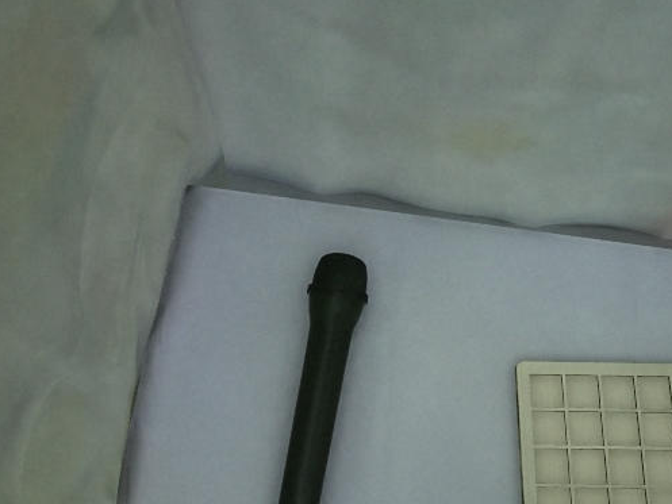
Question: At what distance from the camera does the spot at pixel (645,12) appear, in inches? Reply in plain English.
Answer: The spot at pixel (645,12) sits about 16.9 inches away.

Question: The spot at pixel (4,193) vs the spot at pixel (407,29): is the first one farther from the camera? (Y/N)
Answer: N.

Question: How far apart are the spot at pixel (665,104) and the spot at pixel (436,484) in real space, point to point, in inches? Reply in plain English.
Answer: I'd say 13.1 inches.

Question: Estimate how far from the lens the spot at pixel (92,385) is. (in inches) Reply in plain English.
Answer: It's about 22.2 inches away.

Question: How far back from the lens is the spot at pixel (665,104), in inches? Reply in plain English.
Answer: It's 20.4 inches away.

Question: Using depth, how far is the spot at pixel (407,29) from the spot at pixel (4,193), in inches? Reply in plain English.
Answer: I get 9.2 inches.

